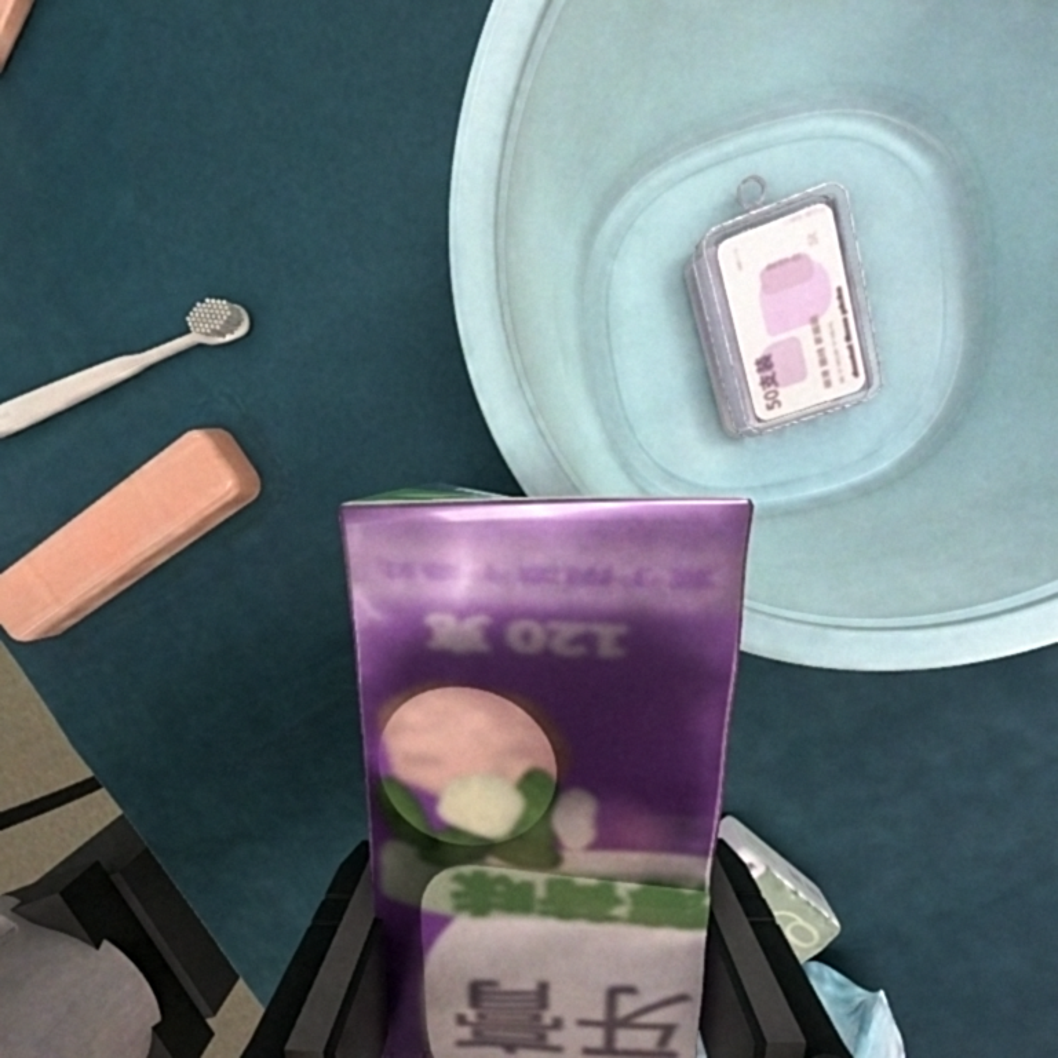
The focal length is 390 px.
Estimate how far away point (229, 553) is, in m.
0.232
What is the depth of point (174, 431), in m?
0.222
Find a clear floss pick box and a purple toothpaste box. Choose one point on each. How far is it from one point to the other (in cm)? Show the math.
Clear floss pick box: pixel (802, 292), depth: about 15.5 cm
Purple toothpaste box: pixel (608, 761), depth: about 5.7 cm
Difference in the image plane: about 16.2 cm
Depth difference = 15.5 - 5.7 = 9.8 cm
Total distance = sqrt(difference in the image plane^2 + depth difference^2) = sqrt(16.2^2 + 9.8^2) = 18.9 cm
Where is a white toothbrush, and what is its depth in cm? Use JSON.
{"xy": [26, 407], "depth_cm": 21.9}
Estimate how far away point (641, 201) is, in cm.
17.8
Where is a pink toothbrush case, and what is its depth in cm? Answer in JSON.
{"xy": [99, 543], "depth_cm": 22.0}
